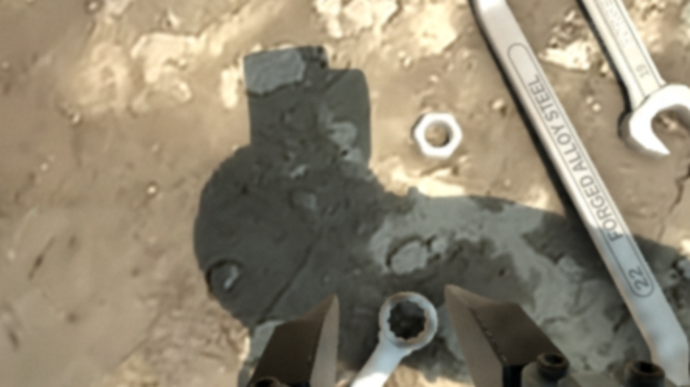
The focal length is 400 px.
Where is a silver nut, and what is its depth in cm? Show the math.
Pixel: (449, 118)
Opposite edges: (413, 135), (462, 135)
Apparent size = 462 - 413 = 49 px
True size ≈ 2.3 cm
Depth = focal length * true size / apparent size = 400 * 2.3 / 49 = 18.8 cm
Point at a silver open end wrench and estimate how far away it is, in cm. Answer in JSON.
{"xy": [619, 31], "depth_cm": 19.0}
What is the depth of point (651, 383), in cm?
6.1
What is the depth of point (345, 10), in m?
0.20
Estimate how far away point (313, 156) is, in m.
0.20
